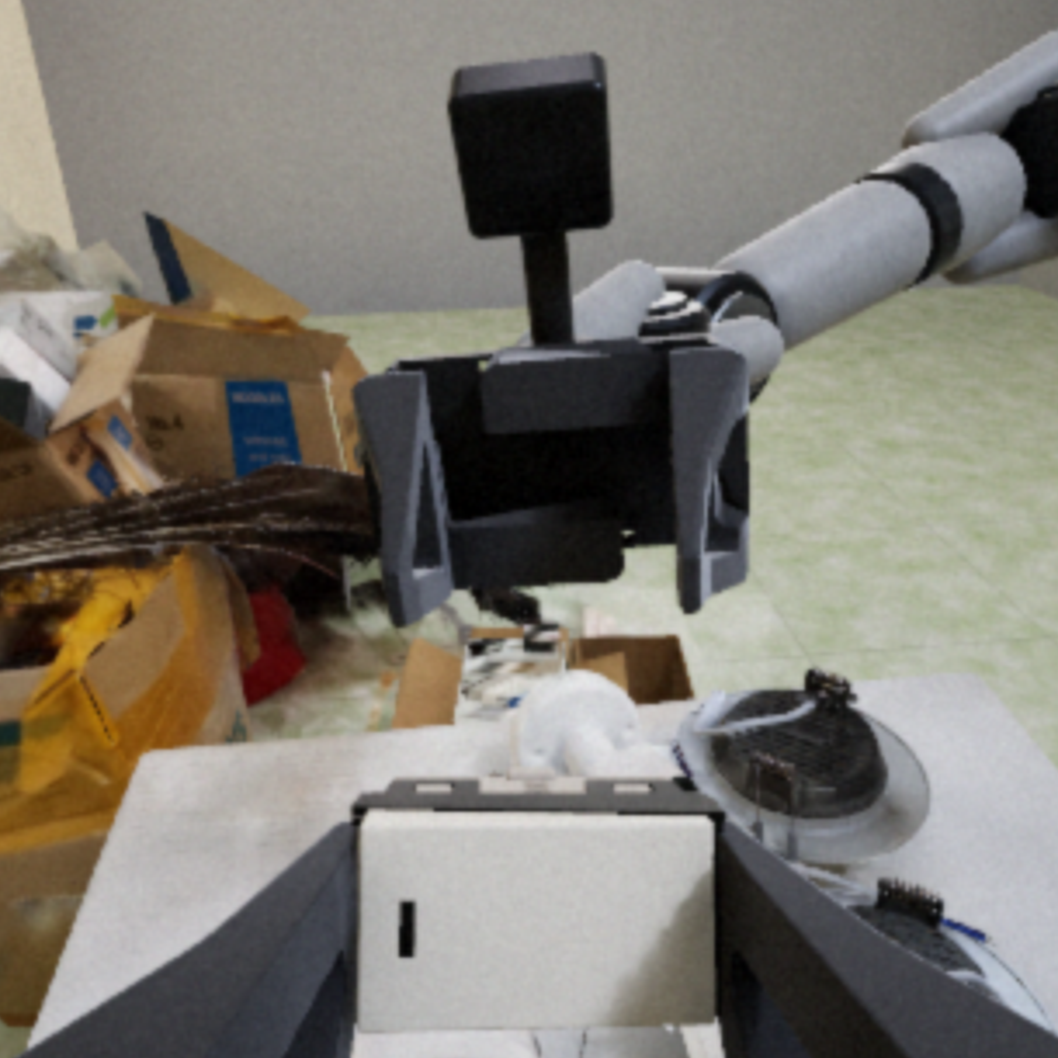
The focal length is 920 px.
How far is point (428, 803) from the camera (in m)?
0.110
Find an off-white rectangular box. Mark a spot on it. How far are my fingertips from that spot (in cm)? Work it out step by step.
Where the fingertips would meet: at (535, 864), depth ≈ 11.3 cm
Off-white rectangular box: at (594, 900), depth ≈ 10.1 cm
Ahead = object depth - fingertip depth = 10.1 - 11.3 = -1.2 cm
Right of the fingertips ≈ 0.6 cm
Down from the fingertips ≈ 0.0 cm
Total distance = sqrt(ahead^2 + right^2 + down^2) = sqrt((-1.2)^2 + 0.6^2 + 0.0^2) = 1.3 cm
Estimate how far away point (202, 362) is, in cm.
139.7
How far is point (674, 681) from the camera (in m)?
1.296
